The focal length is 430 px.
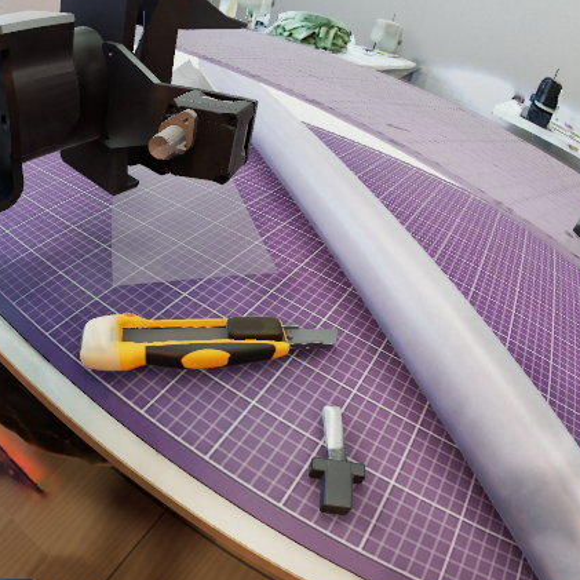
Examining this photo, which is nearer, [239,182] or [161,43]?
[161,43]

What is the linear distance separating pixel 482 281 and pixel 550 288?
112 mm

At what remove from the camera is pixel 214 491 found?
0.214m

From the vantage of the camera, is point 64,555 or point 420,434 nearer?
point 420,434

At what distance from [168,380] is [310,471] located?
108 mm

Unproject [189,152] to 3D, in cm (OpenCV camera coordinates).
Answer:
(-3.3, -4.5, 13.3)

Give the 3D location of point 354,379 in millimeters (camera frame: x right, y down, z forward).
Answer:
(45, 63, 293)

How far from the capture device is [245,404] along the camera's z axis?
0.262m

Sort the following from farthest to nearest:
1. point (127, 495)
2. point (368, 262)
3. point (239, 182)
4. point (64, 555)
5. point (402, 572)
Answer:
point (127, 495)
point (64, 555)
point (239, 182)
point (368, 262)
point (402, 572)

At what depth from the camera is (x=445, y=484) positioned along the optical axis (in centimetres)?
23.6

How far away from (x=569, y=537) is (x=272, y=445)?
17.9 cm

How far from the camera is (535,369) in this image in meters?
0.335

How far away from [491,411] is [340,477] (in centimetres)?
9.5

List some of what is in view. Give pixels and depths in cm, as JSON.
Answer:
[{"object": "clear ruler", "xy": [531, 189], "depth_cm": 15.5}]

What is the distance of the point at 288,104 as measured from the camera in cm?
82.8

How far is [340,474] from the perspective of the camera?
22.1 cm

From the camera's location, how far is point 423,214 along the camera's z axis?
52.6cm

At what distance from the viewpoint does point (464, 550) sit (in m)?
0.201
